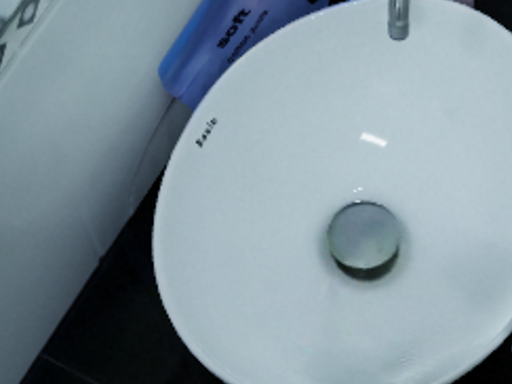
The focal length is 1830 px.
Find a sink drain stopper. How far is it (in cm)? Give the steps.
Location: (363, 228)
Endpoints: (339, 259), (389, 209)
Span in pixels = sqrt((389 - 339)^2 + (259 - 209)^2) = 71 px
Physical span: about 6.7 cm
Depth = focal length * physical span / span in pixels = 1830 * 6.7 / 71 = 172.7 cm
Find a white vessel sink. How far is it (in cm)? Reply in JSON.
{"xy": [470, 228], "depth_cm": 166.8}
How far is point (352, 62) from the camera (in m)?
1.670
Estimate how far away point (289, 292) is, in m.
1.637
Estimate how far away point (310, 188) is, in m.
1.682
